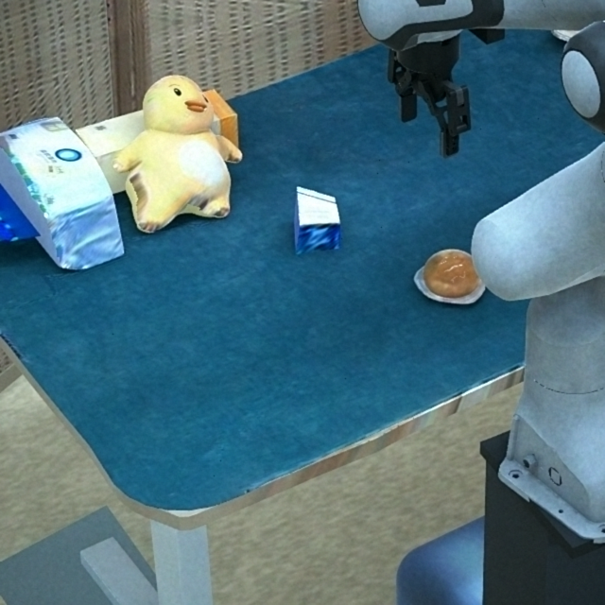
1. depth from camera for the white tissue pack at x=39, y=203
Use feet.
About 10.1 ft.
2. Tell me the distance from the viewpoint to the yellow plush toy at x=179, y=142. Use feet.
About 10.4 ft.
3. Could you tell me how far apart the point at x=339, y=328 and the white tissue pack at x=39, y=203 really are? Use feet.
About 1.4 ft.
